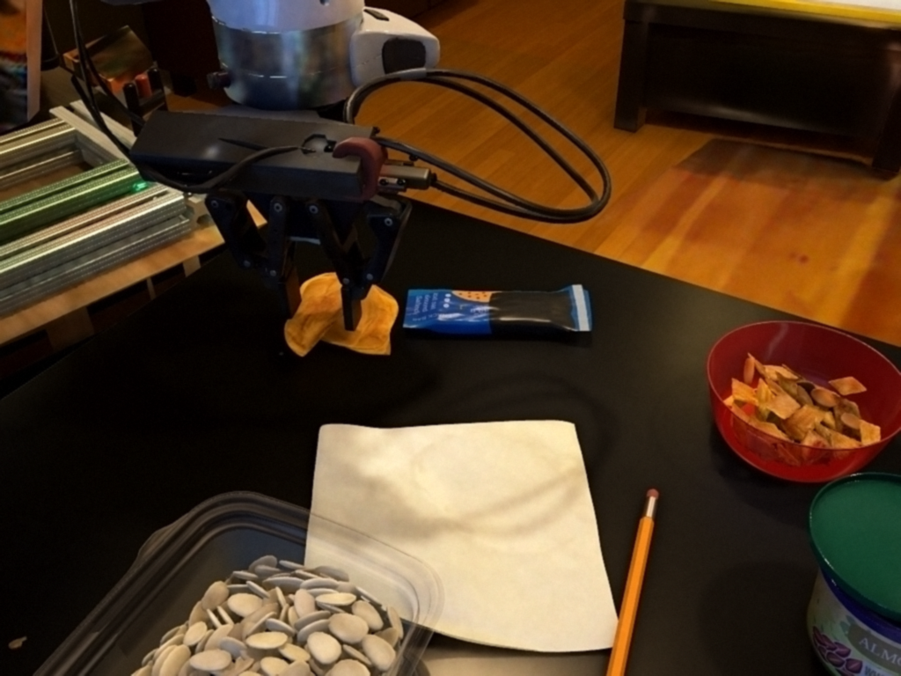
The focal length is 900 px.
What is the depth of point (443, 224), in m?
0.789
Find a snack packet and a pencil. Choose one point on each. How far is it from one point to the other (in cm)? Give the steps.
Snack packet: at (490, 319), depth ≈ 65.6 cm
Pencil: at (644, 543), depth ≈ 50.2 cm
Gap across the image ≈ 15.1 cm
Depth gap = 65.6 - 50.2 = 15.4 cm
Straight-line distance = √(gap across the image² + depth gap²) = √(15.1² + 15.4²) = 21.6 cm
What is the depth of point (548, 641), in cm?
45.9
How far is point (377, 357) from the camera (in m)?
0.646
